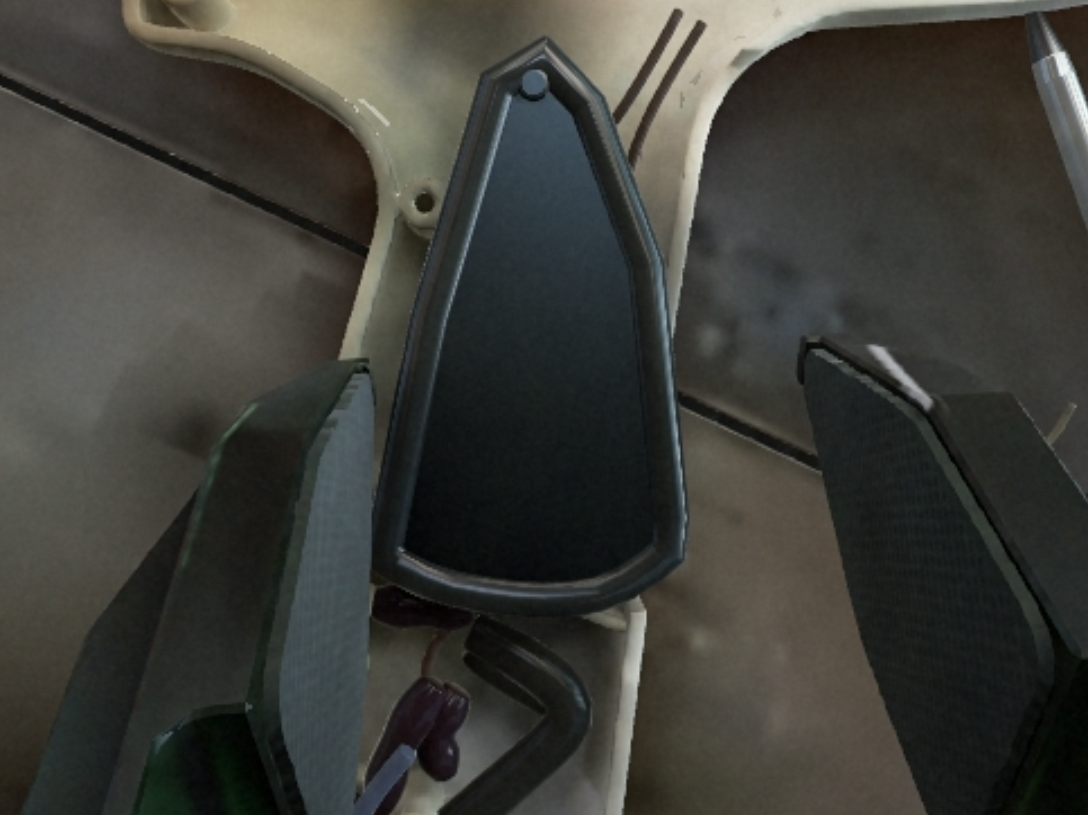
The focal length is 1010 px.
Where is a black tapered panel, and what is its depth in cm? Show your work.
Pixel: (568, 494)
Opposite edges: (513, 616), (608, 108)
Span in the image = √((608 − 513)² + (616 − 108)²) = 517 px
True span ≈ 5.5 cm
Depth = focal length × true span ÷ span in the image = 1010 × 5.5 ÷ 517 = 10.7 cm
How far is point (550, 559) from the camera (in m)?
0.109
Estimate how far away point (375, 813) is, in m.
0.118
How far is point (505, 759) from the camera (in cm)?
11.9
